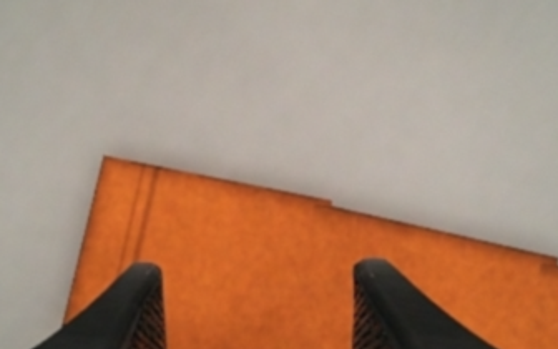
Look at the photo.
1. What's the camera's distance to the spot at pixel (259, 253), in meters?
0.206 m
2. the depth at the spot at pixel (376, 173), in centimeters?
21.3 cm
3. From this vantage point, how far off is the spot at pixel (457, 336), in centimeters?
8.9 cm
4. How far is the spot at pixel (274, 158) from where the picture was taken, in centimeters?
21.6 cm
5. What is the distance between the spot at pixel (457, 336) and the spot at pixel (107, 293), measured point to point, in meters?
0.054 m
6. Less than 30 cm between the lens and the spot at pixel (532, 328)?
yes
